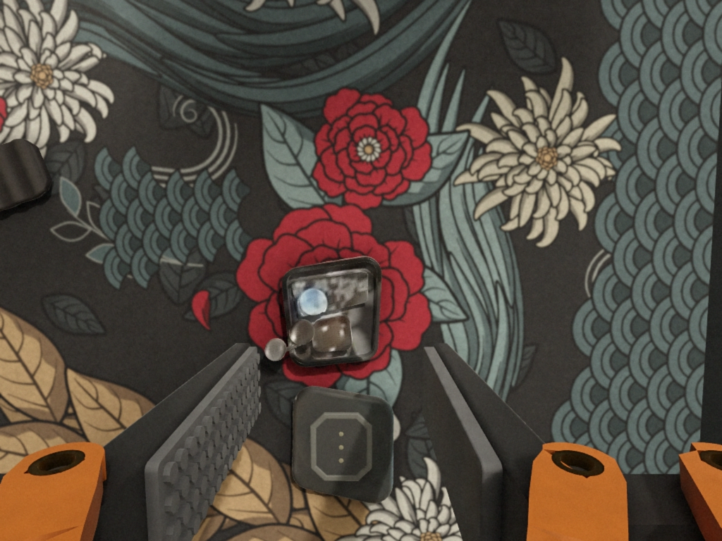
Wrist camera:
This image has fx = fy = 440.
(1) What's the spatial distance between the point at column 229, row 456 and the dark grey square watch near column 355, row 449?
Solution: My estimate is 7.7cm.
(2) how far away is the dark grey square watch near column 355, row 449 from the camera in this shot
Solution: Approximately 16.5cm.
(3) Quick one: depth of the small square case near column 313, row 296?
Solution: Around 15.6cm.
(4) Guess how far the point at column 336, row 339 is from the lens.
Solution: It's roughly 15.9cm from the lens.
